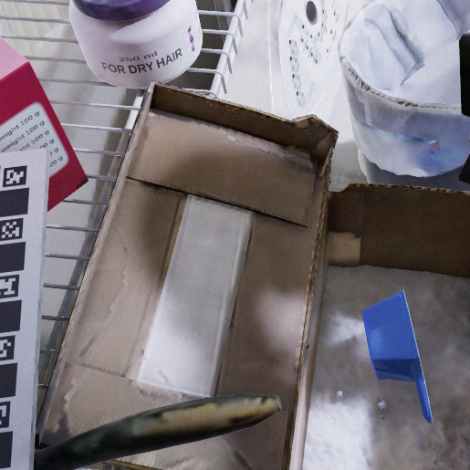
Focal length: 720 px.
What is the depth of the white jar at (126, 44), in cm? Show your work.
Real span ≈ 10.1 cm
Opposite edges: (79, 44), (201, 44)
Span in the image = 201 - 79 = 122 px
Depth = focal length * real span / span in the image = 720 * 10.1 / 122 = 59.6 cm
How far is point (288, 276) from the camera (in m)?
0.55
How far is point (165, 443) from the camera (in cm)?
39.9
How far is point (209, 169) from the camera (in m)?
0.57
